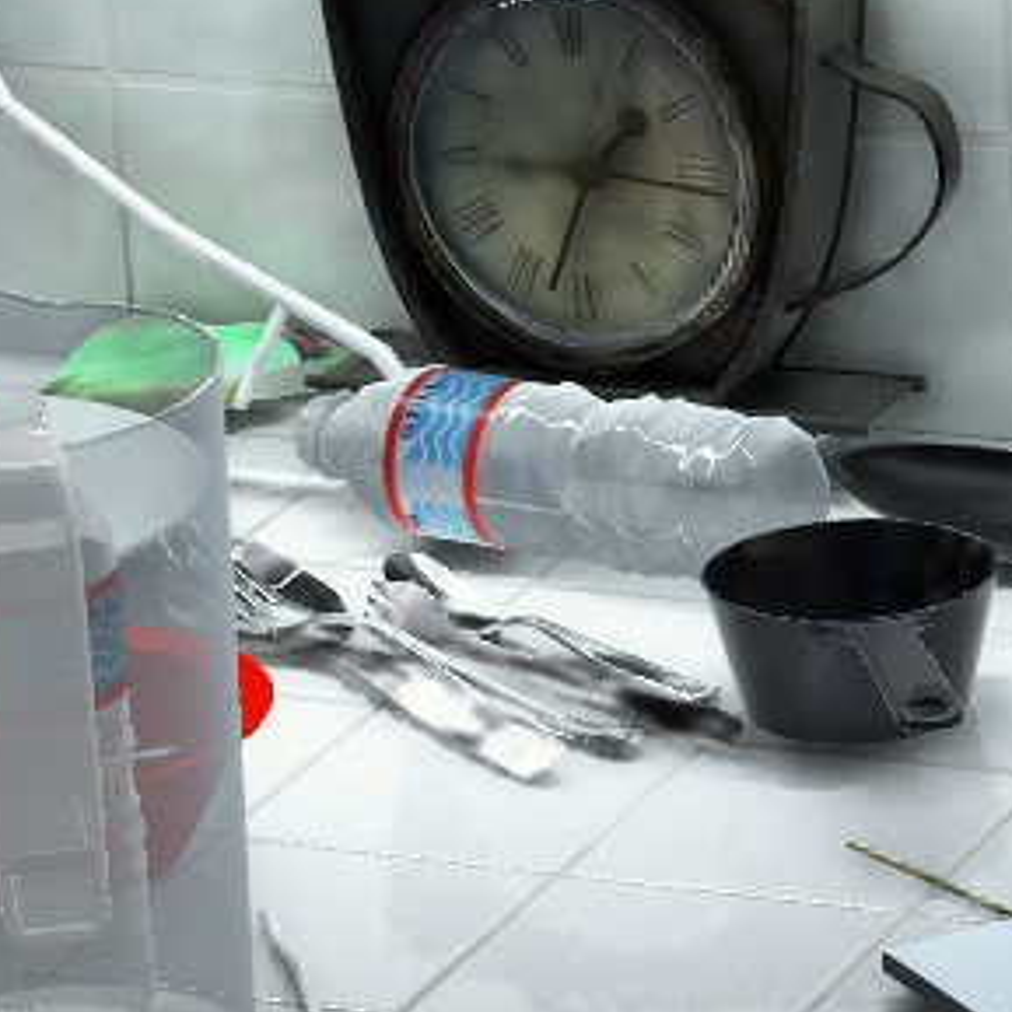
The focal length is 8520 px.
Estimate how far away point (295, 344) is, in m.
2.920
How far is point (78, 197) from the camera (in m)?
2.949
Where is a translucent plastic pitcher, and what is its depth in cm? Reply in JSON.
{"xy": [43, 800], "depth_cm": 224.9}
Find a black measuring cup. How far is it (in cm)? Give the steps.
Location: (793, 607)
Edge pixels: (718, 632), (983, 632)
Size in pixels = 983 - 718 = 265 px
Actual size ~ 8.1 cm
Distance = focal length * actual size / size in pixels = 8520 * 8.1 / 265 = 260.4 cm
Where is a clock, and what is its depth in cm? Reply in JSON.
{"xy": [527, 71], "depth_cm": 279.0}
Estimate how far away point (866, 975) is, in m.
2.420
